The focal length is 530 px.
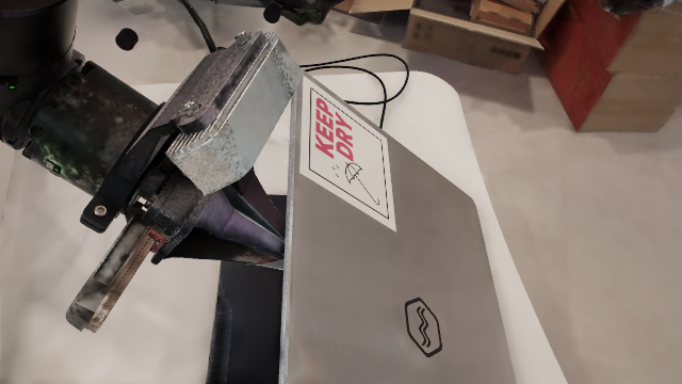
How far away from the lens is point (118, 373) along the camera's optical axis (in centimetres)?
39.3

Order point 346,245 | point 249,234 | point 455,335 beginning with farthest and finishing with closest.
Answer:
1. point 455,335
2. point 346,245
3. point 249,234

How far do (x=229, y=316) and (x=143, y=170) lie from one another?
20.4 cm

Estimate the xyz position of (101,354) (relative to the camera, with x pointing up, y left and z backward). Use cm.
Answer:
(-12.2, 17.9, -40.0)

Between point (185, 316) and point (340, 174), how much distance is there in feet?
0.60

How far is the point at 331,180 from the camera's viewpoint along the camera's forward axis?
33.9 centimetres

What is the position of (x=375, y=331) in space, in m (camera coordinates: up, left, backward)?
(-0.079, -0.020, -0.302)

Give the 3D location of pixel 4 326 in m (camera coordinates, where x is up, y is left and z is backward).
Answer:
(-0.102, 0.255, -0.405)

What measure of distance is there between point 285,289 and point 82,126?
0.12 m

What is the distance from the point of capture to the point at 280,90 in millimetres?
224

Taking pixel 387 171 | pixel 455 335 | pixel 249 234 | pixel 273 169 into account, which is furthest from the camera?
pixel 273 169

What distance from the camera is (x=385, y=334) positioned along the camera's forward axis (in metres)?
0.31

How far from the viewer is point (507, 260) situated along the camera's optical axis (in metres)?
0.49

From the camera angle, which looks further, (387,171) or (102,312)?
(387,171)

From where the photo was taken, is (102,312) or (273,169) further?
(273,169)

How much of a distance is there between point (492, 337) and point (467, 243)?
0.08m

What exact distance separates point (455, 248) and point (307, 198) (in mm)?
164

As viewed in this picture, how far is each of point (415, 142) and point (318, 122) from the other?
233mm

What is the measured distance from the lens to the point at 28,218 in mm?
466

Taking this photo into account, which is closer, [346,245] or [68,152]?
[68,152]

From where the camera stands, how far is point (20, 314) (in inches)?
16.25

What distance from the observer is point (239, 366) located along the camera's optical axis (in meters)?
0.39

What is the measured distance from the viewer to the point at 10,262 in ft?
1.44
